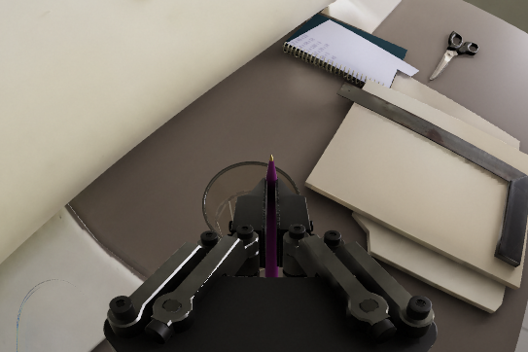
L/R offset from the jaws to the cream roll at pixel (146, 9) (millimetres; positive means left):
129
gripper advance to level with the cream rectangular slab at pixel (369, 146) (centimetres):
26.0
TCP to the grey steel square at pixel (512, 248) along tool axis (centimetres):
10.8
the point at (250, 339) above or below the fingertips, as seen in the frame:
below
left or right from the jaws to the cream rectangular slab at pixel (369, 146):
right
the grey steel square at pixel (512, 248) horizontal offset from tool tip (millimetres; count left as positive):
-319
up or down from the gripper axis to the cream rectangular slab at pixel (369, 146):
down
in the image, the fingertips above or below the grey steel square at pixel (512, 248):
above
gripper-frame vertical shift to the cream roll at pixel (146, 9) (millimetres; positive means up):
103
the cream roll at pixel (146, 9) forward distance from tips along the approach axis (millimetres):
169
